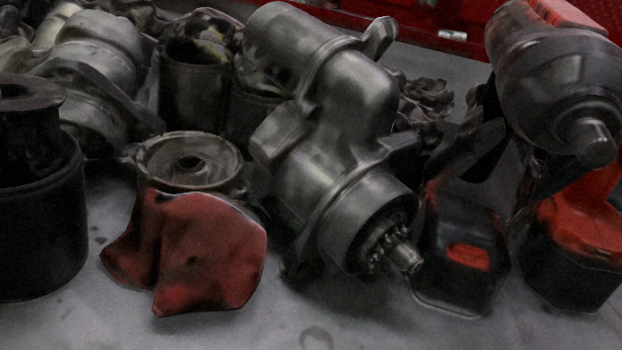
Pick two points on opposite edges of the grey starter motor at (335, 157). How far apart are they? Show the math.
Physical size ≈ 17.8 cm
Edge pixels: (328, 25), (342, 270)
Apparent size = √((342 - 328)² + (270 - 25)²) = 245 px
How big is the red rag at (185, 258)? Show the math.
Physical size ≈ 8.5 cm
Edge pixels: (153, 312), (221, 199)
Apparent size = √((221 - 153)² + (312 - 199)²) = 132 px
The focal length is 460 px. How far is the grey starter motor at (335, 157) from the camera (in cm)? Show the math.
Distance = focal length · physical size / apparent size = 460 · 17.8 / 245 = 33.4 cm
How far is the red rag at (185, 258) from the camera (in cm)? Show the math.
Distance = focal length · physical size / apparent size = 460 · 8.5 / 132 = 29.6 cm
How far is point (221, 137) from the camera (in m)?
0.428
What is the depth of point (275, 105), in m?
0.391
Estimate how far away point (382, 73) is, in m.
0.313
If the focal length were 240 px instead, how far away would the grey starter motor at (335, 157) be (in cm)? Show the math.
Distance = focal length · physical size / apparent size = 240 · 17.8 / 245 = 17.4 cm
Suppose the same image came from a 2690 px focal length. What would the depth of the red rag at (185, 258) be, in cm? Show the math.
Distance = focal length · physical size / apparent size = 2690 · 8.5 / 132 = 173.2 cm
